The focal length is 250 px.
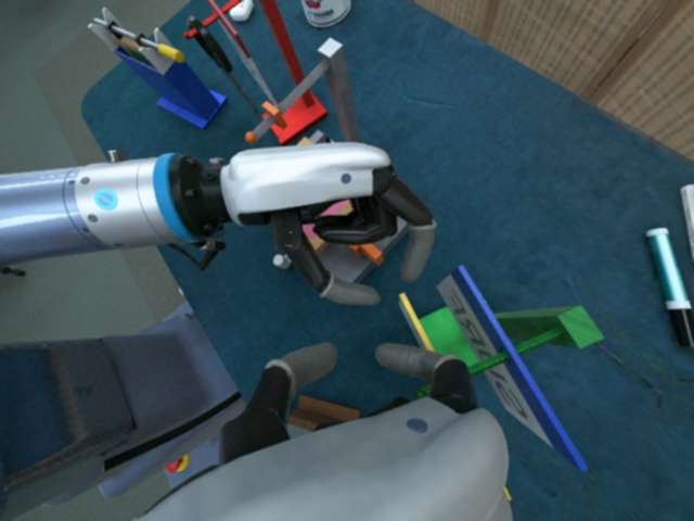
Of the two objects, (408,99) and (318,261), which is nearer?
(318,261)

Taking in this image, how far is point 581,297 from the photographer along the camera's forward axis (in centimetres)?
33.4

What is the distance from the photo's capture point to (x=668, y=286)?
0.308 m

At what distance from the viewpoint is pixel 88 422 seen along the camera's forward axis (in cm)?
36.1

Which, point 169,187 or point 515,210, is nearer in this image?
point 169,187

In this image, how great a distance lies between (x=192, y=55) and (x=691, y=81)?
114.9cm

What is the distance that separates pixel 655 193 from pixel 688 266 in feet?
0.333

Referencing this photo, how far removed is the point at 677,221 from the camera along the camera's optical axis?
333 millimetres

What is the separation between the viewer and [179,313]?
88.6 cm

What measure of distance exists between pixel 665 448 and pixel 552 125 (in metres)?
0.435

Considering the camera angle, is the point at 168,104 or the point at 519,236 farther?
the point at 168,104

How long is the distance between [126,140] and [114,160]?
592 millimetres

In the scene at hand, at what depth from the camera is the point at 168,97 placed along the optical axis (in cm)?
53.9

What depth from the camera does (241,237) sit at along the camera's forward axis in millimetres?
458

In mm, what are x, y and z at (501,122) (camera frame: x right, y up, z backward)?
(250, 224, -412)

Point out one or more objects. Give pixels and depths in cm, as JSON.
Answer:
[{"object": "blue container", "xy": [181, 88], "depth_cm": 46.3}, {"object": "sea sign", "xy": [423, 338], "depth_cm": 17.6}, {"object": "green stand", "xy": [534, 327], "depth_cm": 20.0}, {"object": "surf sign", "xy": [462, 288], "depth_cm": 19.5}]

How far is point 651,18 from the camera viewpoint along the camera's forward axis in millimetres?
603

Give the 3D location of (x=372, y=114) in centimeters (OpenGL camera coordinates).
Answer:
(4.6, 26.6, -46.4)
